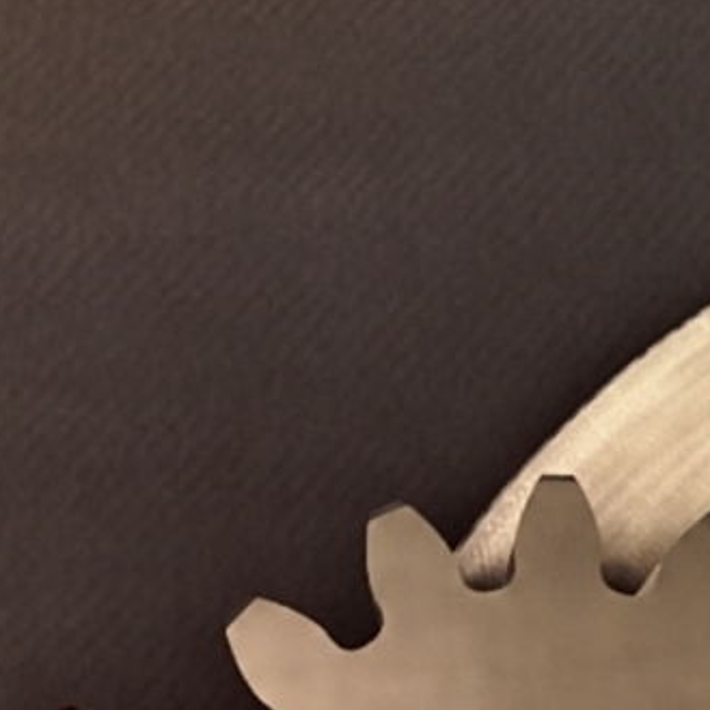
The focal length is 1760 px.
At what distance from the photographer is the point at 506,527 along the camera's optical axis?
116 millimetres

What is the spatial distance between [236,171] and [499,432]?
0.028m

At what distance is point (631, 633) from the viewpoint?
0.087 m

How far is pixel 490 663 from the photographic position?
0.087 meters

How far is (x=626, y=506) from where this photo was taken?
0.379 feet

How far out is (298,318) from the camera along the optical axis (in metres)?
0.128

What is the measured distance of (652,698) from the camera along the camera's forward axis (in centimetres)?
8.6

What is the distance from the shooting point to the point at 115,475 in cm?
12.6

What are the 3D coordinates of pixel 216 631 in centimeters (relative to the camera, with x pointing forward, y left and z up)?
(12.3, 0.9, -1.9)

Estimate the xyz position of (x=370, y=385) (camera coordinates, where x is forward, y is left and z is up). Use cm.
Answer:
(12.7, -0.1, -0.2)

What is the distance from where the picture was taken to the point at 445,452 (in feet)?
0.411

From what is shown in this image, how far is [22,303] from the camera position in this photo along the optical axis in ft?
0.424

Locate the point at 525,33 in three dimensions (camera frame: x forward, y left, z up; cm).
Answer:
(13.3, -1.3, 2.5)

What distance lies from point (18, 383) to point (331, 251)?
0.024 meters
